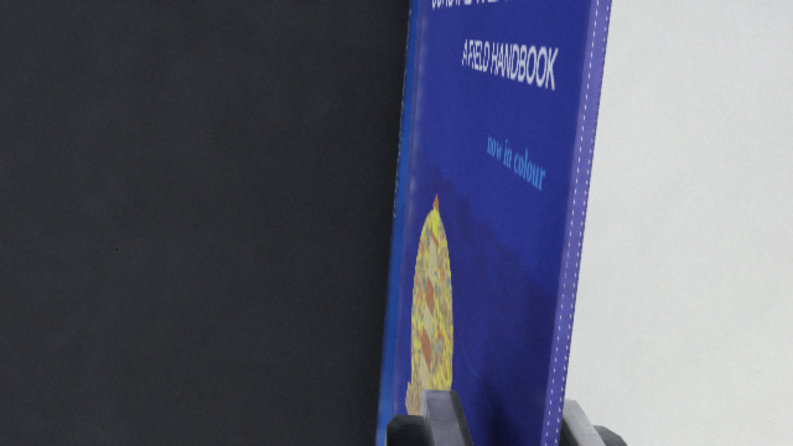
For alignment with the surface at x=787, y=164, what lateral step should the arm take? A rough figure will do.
Right: 13 centimeters.
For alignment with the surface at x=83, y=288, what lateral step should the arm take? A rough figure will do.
Left: 14 centimeters.
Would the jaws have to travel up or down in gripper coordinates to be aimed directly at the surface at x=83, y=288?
Down.
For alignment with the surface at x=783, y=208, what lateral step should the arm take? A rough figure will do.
Right: 13 centimeters.
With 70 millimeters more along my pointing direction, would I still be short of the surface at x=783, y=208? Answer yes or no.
Yes.
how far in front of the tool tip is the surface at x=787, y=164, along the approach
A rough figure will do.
About 15 centimeters.
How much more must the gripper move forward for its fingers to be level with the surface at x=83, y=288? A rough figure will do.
About 19 centimeters.
